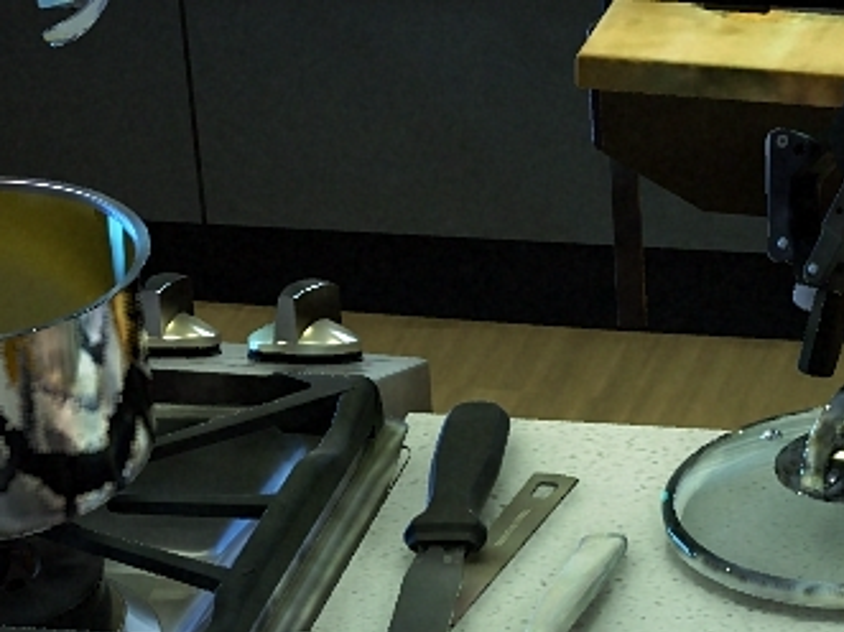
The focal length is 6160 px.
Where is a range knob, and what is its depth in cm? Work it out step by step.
Position in the image: (289, 342)
Opposite edges: (305, 280), (305, 364)
Span in the image = 364 − 280 = 84 px
Physical span ≈ 4.0 cm
Depth = focal length × physical span / span in the image = 6160 × 4.0 / 84 = 293.3 cm
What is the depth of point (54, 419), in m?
2.607
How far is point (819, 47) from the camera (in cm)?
321.0
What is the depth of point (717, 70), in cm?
319.8
